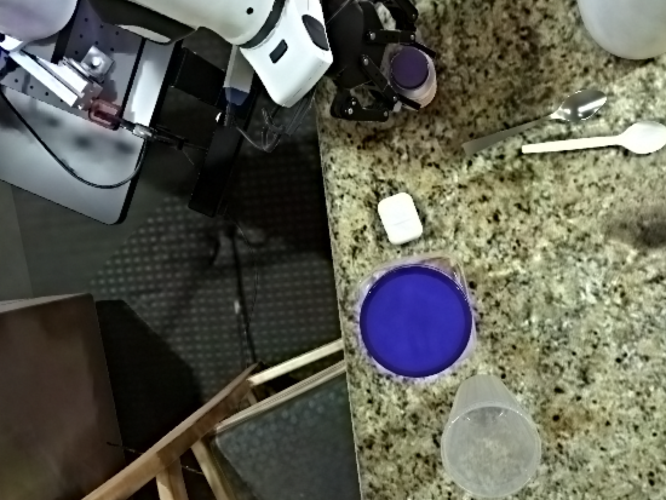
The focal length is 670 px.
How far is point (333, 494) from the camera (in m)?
1.235
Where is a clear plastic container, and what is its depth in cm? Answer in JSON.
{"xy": [498, 448], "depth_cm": 79.2}
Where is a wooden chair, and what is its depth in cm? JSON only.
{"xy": [290, 442], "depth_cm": 123.3}
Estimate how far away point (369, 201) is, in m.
0.821
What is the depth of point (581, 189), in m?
0.806
